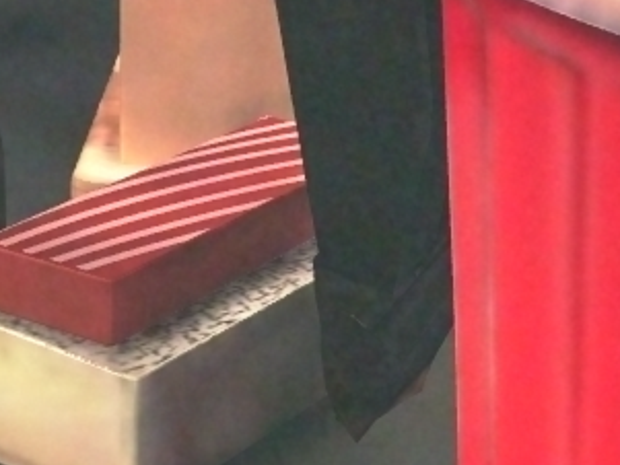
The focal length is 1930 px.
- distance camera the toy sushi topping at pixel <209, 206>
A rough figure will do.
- It's 29 centimetres away.
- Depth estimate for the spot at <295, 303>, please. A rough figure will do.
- Roughly 29 centimetres from the viewpoint.
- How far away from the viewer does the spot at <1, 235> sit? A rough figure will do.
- It's roughly 27 centimetres from the lens.
